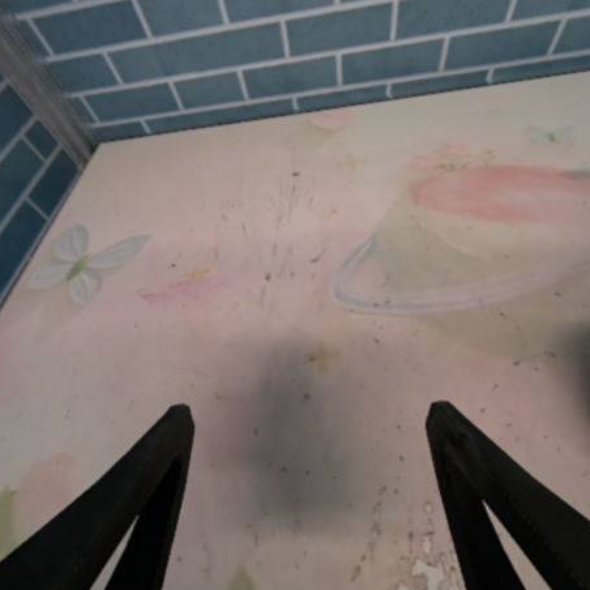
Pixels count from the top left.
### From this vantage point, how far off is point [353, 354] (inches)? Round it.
About 8 inches from the camera.

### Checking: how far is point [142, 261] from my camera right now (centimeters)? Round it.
Somewhere near 30 centimeters.

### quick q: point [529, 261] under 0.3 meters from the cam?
yes

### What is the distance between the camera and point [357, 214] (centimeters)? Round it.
That's 29 centimeters.

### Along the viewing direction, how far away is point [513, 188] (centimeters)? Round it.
27 centimeters.

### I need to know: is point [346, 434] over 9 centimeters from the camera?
yes

